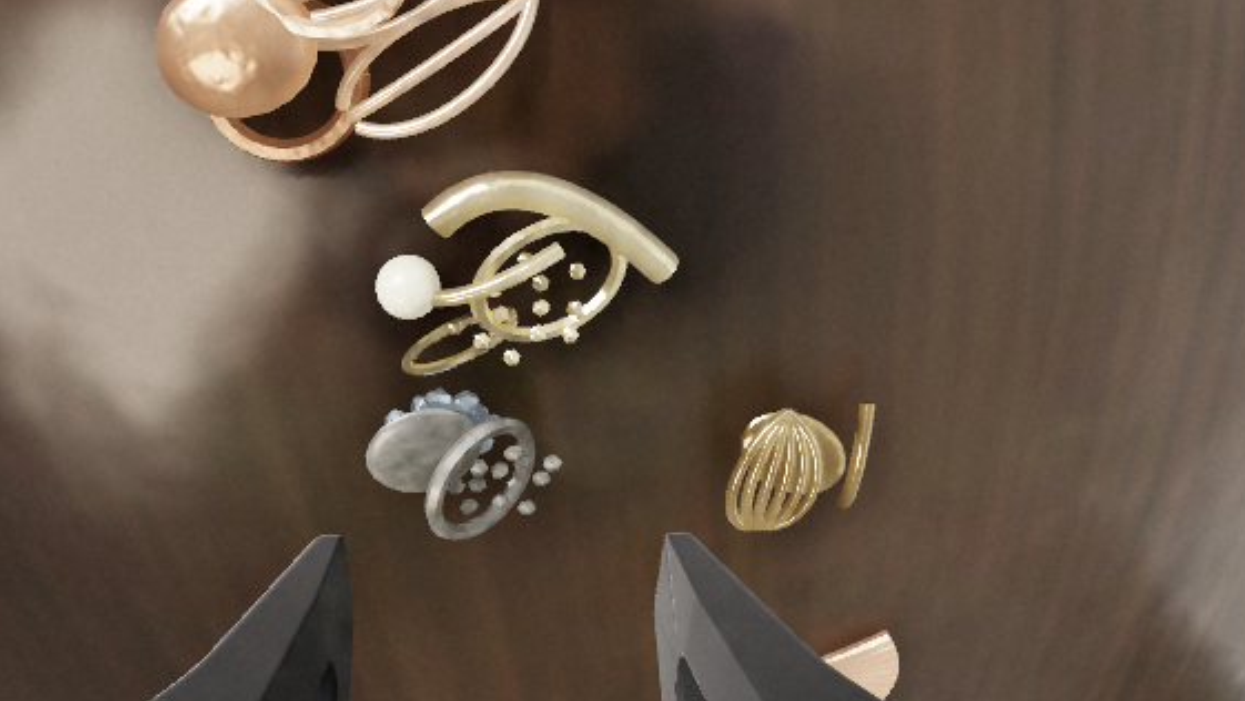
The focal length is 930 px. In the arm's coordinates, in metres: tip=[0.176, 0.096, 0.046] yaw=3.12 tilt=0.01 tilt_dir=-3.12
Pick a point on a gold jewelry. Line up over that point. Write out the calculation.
Gold jewelry: at (402, 285)
Going straight down, the gripper lands at: (502, 507)
Offset right in the image: about -0.012 m
Offset up in the image: about 0.032 m
Image right, in the arm's axes = (cos(yaw), sin(yaw)) = (cos(3.12), sin(3.12)) = (-1.000, 0.022)
Image up, in the arm's axes = (-sin(yaw), cos(yaw)) = (-0.022, -1.000)
Move = offset right * image right + offset up * image up = -0.012 * (-1.000, 0.022) + 0.032 * (-0.022, -1.000) = (0.011, -0.032) m
Target = tip + move = (0.176, 0.096) + (0.011, -0.032) = (0.187, 0.064) m
Length of the move = sqrt(0.011^2 + (-0.032)^2) = 0.034 m
Lined up already (within 0.02 m)? 0.034 >= 0.02, so no
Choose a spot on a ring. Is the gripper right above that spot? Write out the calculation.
Ring: at (442, 449)
Going straight down, the gripper lands at: (502, 507)
Offset right in the image: about -0.008 m
Offset up in the image: about 0.010 m
Image right, in the arm's axes = (cos(yaw), sin(yaw)) = (cos(3.12), sin(3.12)) = (-1.000, 0.022)
Image up, in the arm's axes = (-sin(yaw), cos(yaw)) = (-0.022, -1.000)
Move = offset right * image right + offset up * image up = -0.008 * (-1.000, 0.022) + 0.010 * (-0.022, -1.000) = (0.008, -0.010) m
Target = tip + move = (0.176, 0.096) + (0.008, -0.010) = (0.184, 0.086) m
Length of the move = sqrt(0.008^2 + (-0.010)^2) = 0.013 m
Lined up (within 0.02 m)? 0.013 < 0.02, so yes
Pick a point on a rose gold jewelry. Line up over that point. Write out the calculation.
Rose gold jewelry: at (258, 52)
Going straight down, the gripper lands at: (502, 507)
Offset right in the image: about -0.025 m
Offset up in the image: about 0.060 m
Image right, in the arm's axes = (cos(yaw), sin(yaw)) = (cos(3.12), sin(3.12)) = (-1.000, 0.022)
Image up, in the arm's axes = (-sin(yaw), cos(yaw)) = (-0.022, -1.000)
Move = offset right * image right + offset up * image up = -0.025 * (-1.000, 0.022) + 0.060 * (-0.022, -1.000) = (0.024, -0.061) m
Target = tip + move = (0.176, 0.096) + (0.024, -0.061) = (0.200, 0.035) m
Length of the move = sqrt(0.024^2 + (-0.061)^2) = 0.066 m
Lined up already (within 0.02 m)? 0.066 >= 0.02, so no
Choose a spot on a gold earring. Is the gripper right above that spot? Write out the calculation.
Gold earring: at (773, 438)
Going straight down, the gripper lands at: (502, 507)
Offset right in the image: about 0.035 m
Offset up in the image: about 0.010 m
Image right, in the arm's axes = (cos(yaw), sin(yaw)) = (cos(3.12), sin(3.12)) = (-1.000, 0.022)
Image up, in the arm's axes = (-sin(yaw), cos(yaw)) = (-0.022, -1.000)
Move = offset right * image right + offset up * image up = 0.035 * (-1.000, 0.022) + 0.010 * (-0.022, -1.000) = (-0.035, -0.009) m
Target = tip + move = (0.176, 0.096) + (-0.035, -0.009) = (0.141, 0.087) m
Length of the move = sqrt((-0.035)^2 + (-0.009)^2) = 0.036 m
Lined up (within 0.02 m)? 0.036 >= 0.02, so no
